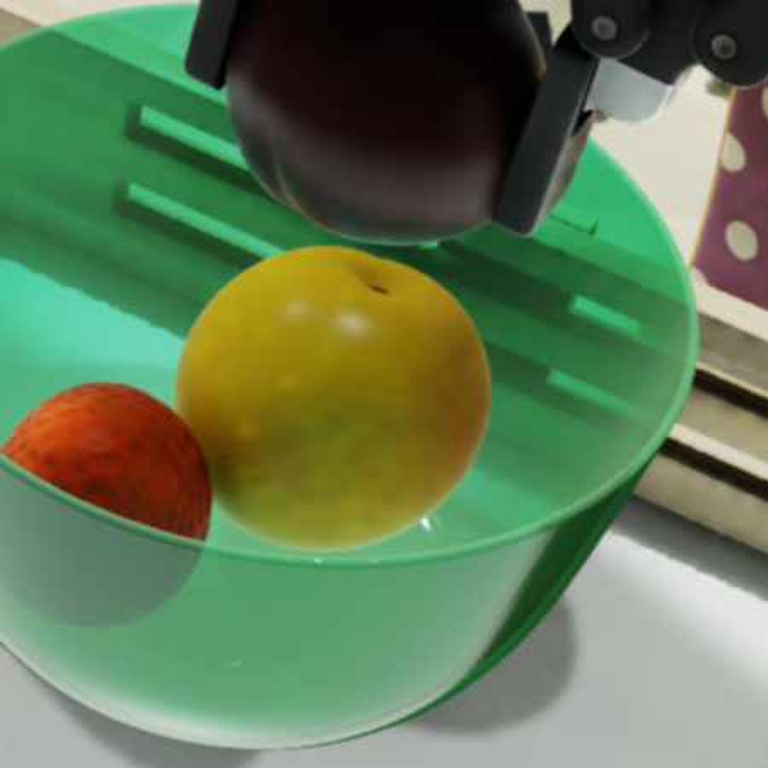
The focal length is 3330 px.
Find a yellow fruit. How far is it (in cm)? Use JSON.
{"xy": [367, 449], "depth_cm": 62.4}
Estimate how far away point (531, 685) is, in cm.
65.4
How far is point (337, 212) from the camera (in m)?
0.54
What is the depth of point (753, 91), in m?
0.69
